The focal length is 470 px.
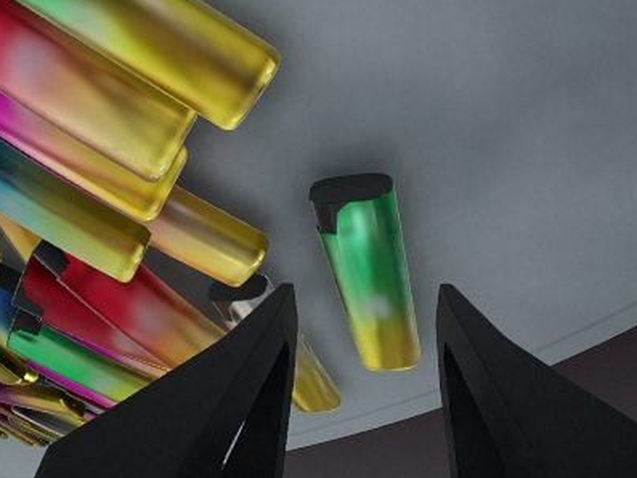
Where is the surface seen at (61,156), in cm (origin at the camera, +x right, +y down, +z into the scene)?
(-5.9, -1.7, 9.6)

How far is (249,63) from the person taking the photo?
8.7 cm

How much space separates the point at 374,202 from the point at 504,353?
47 mm

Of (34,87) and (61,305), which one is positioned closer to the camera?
(34,87)

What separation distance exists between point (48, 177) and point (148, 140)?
35 mm

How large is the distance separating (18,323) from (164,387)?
120mm

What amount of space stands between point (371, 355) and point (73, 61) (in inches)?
4.87

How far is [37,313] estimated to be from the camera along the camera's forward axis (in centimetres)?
13.0

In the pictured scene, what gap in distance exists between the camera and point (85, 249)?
11.4cm

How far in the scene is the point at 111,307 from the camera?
0.129 meters

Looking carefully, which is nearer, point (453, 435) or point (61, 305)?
point (453, 435)

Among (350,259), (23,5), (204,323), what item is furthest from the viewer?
(204,323)

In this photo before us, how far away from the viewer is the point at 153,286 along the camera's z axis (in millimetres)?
138

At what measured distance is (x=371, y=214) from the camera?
110 mm

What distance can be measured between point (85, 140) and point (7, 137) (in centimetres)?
2.4

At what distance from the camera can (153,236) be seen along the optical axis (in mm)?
123

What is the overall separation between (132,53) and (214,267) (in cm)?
6.3

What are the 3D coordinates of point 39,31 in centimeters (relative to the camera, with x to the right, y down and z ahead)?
(-6.2, -4.2, 8.3)

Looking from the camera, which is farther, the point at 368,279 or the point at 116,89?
the point at 368,279

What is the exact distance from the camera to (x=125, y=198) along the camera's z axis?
4.03 inches

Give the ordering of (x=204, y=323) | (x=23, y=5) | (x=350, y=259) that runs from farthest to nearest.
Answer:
(x=204, y=323) > (x=350, y=259) > (x=23, y=5)

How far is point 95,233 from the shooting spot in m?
0.110

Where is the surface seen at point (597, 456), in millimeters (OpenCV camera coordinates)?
(32, 27, 45)
